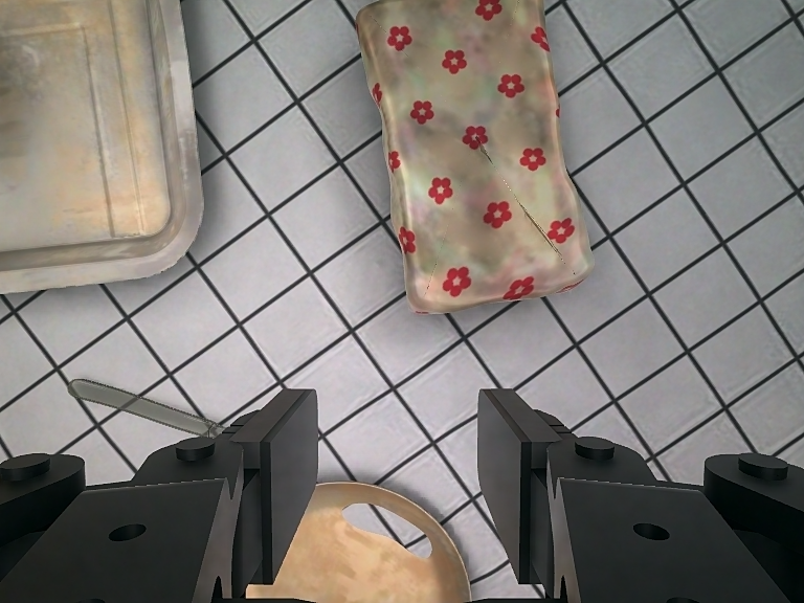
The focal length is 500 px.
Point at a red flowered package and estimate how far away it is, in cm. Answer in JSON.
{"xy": [436, 102], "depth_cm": 22.8}
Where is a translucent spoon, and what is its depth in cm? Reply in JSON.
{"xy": [168, 412], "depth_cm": 26.5}
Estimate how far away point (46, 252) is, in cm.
25.8
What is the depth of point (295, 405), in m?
0.094
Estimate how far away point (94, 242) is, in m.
0.261
